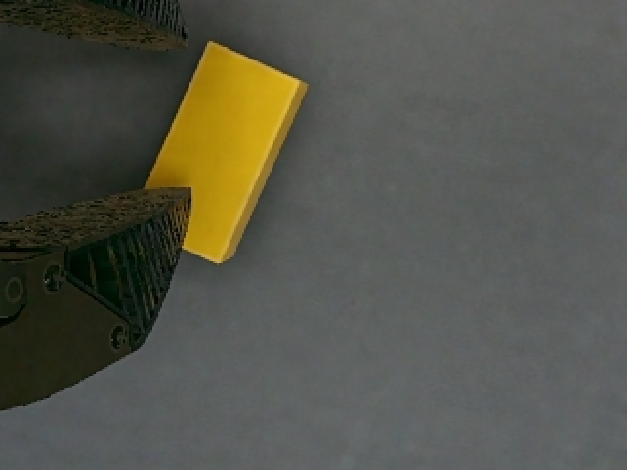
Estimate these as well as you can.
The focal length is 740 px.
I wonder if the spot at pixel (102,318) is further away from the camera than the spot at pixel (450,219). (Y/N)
N.
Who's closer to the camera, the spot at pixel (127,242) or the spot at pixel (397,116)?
spot at pixel (127,242)
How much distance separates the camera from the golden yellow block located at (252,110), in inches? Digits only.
8
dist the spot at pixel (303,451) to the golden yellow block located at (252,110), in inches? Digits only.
4
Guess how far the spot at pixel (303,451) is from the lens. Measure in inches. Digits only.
9
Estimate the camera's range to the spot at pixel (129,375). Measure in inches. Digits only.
10
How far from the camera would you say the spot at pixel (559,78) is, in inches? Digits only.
8
